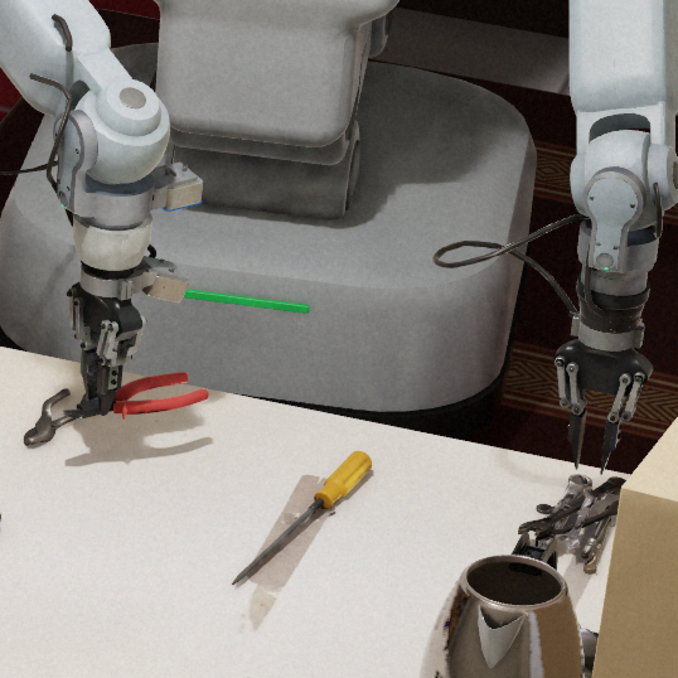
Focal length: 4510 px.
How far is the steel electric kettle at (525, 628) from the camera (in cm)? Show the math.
Actual size ≈ 13.0 cm
Opposite edges: (432, 628), (579, 628)
Apparent size = 579 - 432 = 147 px
Distance from the camera = focal length · actual size / apparent size = 4510 · 13.0 / 147 = 398.8 cm
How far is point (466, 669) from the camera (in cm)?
397.2
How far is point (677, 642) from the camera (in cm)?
387.9
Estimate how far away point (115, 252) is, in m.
4.305
